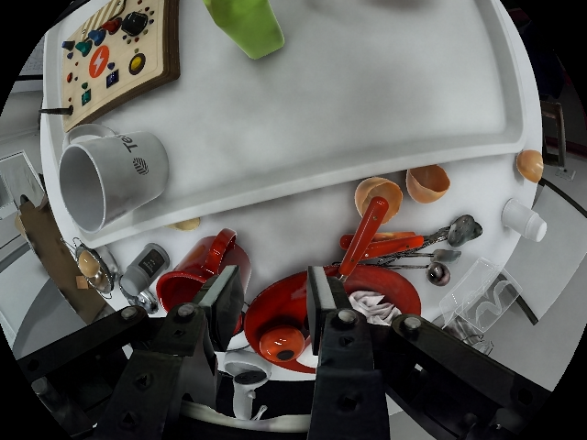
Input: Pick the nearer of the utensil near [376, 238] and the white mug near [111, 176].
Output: white mug
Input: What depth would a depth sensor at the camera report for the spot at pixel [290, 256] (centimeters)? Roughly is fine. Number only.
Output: 24
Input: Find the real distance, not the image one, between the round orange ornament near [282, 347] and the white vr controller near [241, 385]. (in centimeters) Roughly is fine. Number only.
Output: 16
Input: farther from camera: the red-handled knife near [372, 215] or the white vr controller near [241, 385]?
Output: white vr controller
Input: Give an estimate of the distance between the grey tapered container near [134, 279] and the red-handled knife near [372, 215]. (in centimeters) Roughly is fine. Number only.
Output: 26
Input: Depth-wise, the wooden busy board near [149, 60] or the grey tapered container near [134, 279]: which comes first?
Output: wooden busy board
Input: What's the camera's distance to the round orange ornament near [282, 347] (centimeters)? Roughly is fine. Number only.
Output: 24
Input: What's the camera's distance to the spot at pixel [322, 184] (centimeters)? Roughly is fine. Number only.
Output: 18
